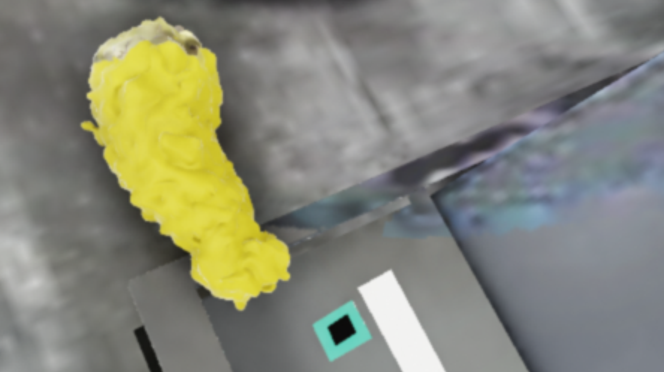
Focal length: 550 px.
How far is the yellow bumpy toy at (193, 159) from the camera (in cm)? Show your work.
Actual size ≈ 7.9 cm
Edge pixels: (114, 39), (275, 283)
Size in the image = √((275 - 114)² + (283 - 39)²) = 292 px
Depth = focal length × actual size / size in the image = 550 × 7.9 / 292 = 14.9 cm
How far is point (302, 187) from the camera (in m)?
0.181
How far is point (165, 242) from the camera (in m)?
0.167
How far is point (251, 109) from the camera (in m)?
0.186
